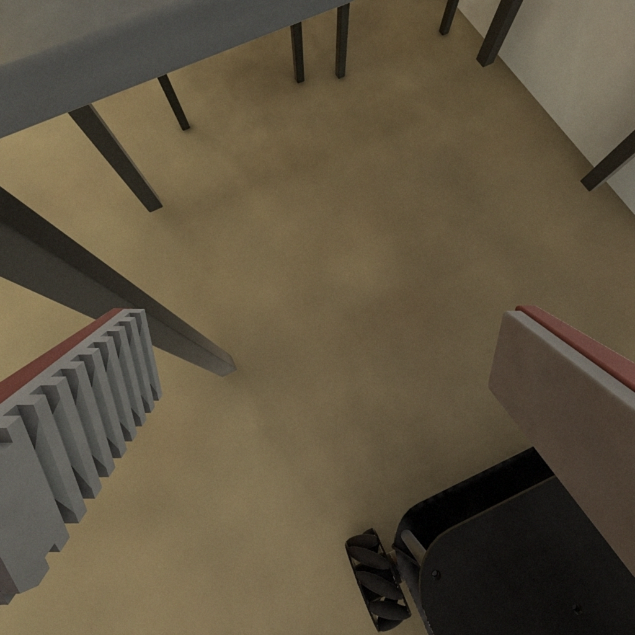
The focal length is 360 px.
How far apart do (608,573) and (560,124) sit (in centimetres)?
109.9

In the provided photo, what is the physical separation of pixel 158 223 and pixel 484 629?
1046mm

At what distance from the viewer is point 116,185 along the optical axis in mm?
1005

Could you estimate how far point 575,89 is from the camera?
958 millimetres

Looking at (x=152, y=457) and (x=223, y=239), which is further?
(x=223, y=239)

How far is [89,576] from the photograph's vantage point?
0.742 metres

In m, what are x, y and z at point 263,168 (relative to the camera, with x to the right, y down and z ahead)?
(-0.153, -0.420, 1.015)

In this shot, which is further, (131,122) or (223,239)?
(131,122)

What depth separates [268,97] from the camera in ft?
3.562

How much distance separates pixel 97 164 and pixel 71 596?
105.3 cm

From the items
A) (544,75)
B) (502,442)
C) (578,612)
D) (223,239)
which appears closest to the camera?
(578,612)

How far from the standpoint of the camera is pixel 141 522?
768 millimetres

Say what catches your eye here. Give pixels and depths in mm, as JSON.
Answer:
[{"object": "furniture", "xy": [297, 49], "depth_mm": 998}]

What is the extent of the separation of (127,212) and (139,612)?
3.049ft

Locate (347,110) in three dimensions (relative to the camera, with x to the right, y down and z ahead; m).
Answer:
(0.089, -0.615, 1.069)

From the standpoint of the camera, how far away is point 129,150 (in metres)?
1.037

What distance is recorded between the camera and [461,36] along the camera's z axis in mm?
1144

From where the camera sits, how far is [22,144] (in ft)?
3.436
